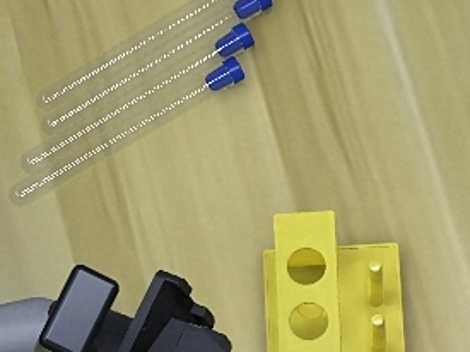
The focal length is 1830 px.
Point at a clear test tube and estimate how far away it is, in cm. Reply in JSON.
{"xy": [117, 144], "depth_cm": 112.2}
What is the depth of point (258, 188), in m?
1.127
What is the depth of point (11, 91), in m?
1.147
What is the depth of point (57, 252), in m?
1.124
